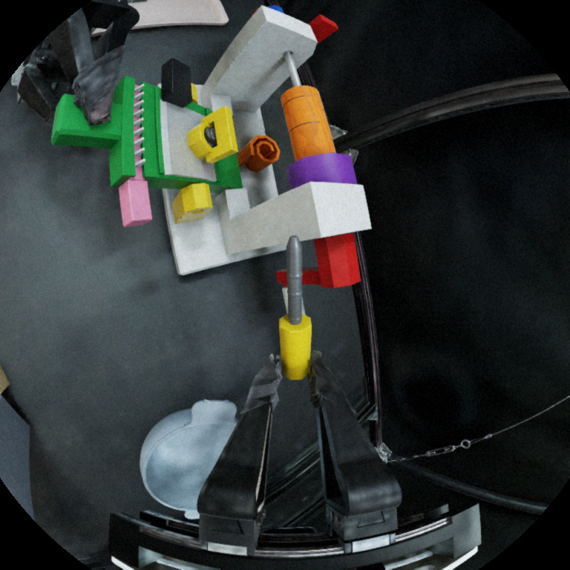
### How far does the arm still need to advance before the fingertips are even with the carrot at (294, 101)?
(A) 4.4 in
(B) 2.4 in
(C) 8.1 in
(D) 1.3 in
(A)

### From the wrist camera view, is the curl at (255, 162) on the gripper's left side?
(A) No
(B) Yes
(B)

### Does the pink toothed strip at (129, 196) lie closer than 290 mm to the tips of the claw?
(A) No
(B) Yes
(B)

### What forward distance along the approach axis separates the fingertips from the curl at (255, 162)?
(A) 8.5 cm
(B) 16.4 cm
(B)

